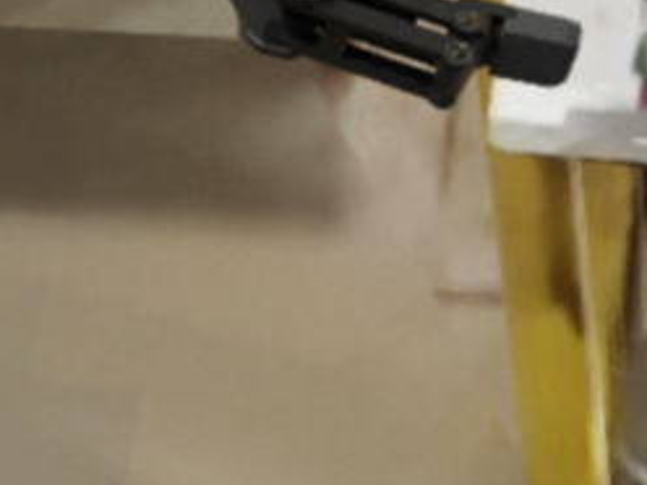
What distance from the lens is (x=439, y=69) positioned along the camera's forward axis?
114.1 cm

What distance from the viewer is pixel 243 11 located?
1.15 m

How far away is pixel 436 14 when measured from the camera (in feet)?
3.74

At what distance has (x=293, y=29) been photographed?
114.9 cm
